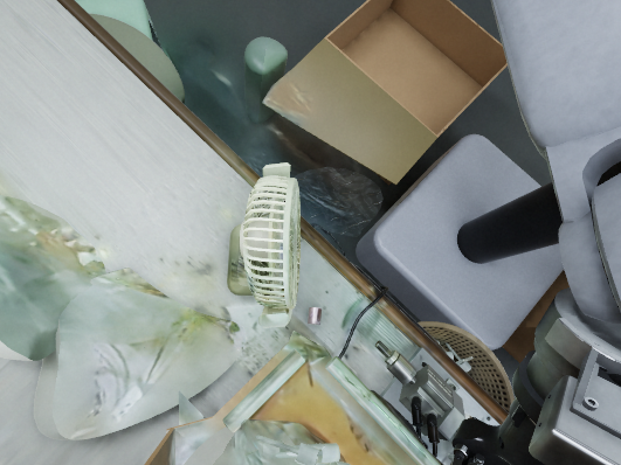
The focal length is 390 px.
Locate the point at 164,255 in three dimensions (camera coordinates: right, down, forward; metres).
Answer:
(-0.237, 0.037, 0.595)

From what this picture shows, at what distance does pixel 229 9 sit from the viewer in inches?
60.65

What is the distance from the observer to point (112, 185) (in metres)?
0.61

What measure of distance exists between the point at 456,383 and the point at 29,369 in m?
0.64

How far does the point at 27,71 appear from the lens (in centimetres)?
63.0

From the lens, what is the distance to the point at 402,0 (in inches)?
53.13

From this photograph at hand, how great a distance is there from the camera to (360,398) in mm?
478

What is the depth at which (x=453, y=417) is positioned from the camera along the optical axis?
1.697ft

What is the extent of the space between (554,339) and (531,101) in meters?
0.13

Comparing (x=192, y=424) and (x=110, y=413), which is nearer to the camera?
(x=192, y=424)

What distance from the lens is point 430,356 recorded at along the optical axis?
614 mm

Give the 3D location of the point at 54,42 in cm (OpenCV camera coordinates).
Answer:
(-45.4, -33.4, 65.2)

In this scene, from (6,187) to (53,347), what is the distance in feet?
0.92

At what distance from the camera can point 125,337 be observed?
1.743 feet

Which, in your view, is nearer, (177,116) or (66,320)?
(66,320)

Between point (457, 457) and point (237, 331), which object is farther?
point (237, 331)

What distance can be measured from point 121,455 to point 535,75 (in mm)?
633
